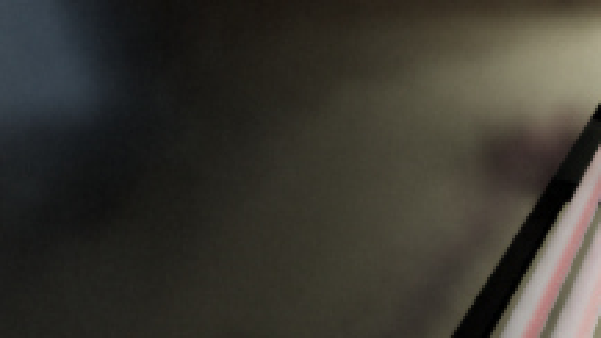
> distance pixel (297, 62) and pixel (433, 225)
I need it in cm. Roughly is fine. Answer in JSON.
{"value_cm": 4}
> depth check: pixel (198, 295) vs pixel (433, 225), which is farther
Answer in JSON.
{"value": "pixel (433, 225)"}
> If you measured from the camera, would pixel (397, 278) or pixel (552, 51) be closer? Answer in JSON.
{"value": "pixel (397, 278)"}
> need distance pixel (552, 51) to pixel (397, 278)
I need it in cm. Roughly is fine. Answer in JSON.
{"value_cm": 8}
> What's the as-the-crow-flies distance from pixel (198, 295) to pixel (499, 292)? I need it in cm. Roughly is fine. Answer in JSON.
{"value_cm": 10}
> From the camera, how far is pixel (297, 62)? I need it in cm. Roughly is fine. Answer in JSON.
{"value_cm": 6}
